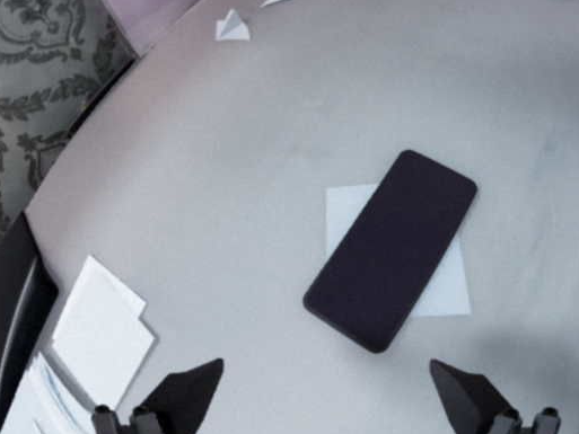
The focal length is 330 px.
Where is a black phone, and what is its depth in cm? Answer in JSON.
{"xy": [405, 210], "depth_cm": 24.1}
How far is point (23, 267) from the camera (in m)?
0.30
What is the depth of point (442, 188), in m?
0.24
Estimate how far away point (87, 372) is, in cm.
24.0
